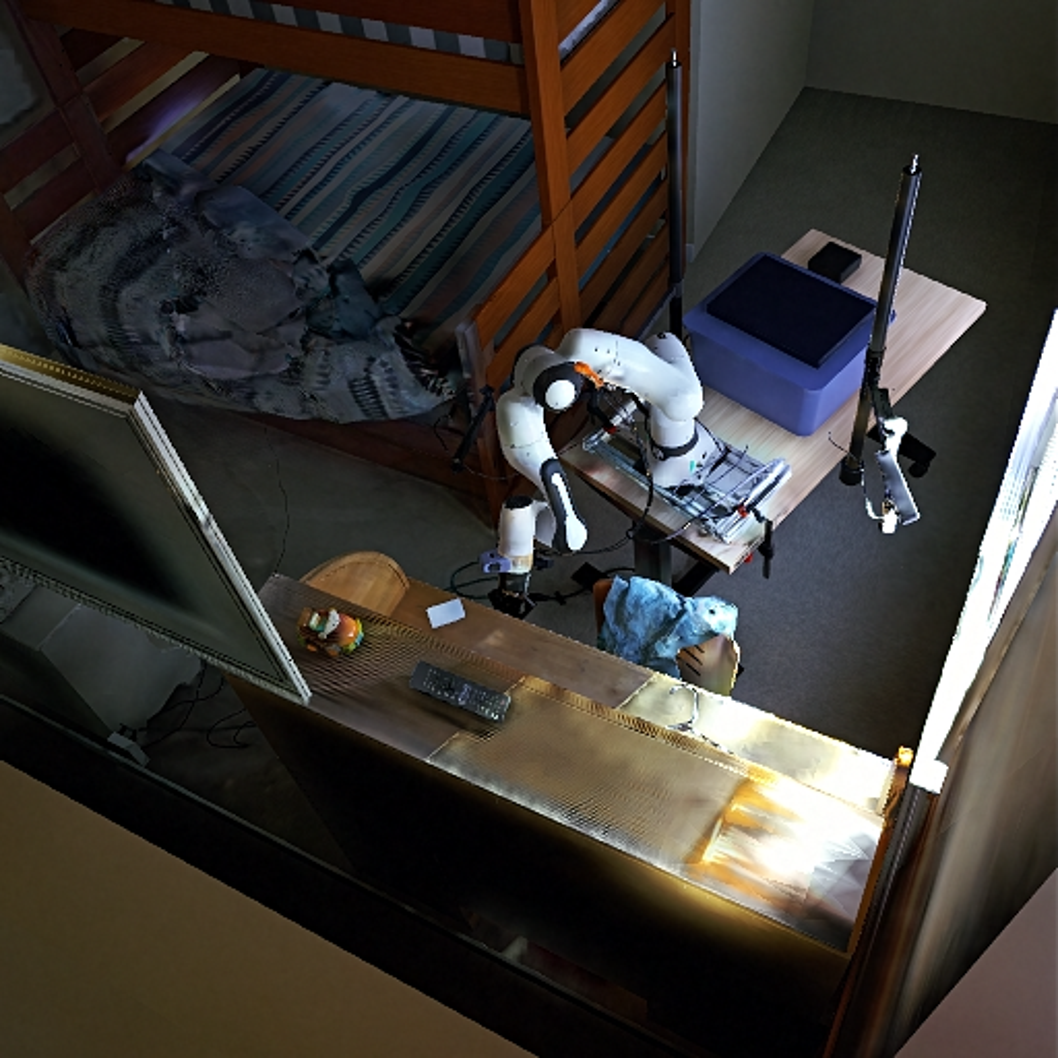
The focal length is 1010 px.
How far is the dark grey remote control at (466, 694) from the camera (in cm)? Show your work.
Real span ≈ 18.8 cm
Edge pixels: (413, 673), (505, 710)
Span in pixels = √((505 - 413)² + (710 - 673)²) = 99 px
Depth = focal length · real span / span in pixels = 1010 · 18.8 / 99 = 191.8 cm
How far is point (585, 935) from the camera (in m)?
2.22
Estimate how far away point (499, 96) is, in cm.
289.0
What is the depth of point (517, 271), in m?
3.00
